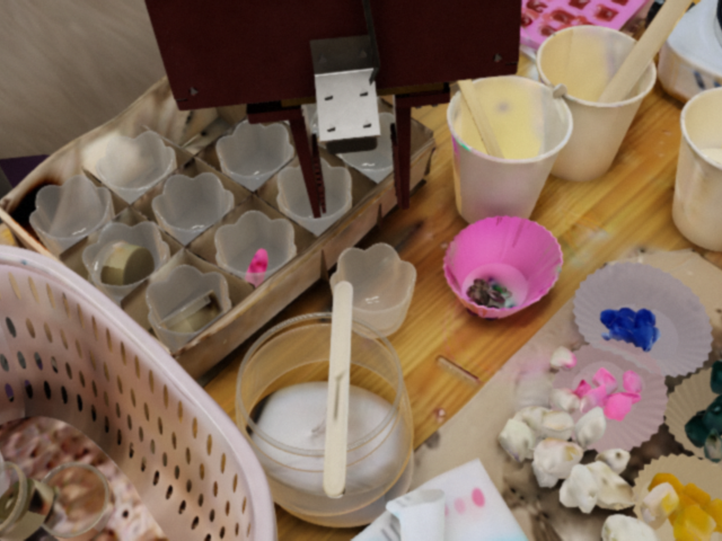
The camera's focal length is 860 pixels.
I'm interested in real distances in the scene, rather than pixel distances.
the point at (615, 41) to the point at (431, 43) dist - 284 mm
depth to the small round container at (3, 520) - 501 mm
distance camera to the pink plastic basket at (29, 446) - 542 mm
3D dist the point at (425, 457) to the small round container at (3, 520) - 251 mm
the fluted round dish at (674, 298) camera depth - 572 mm
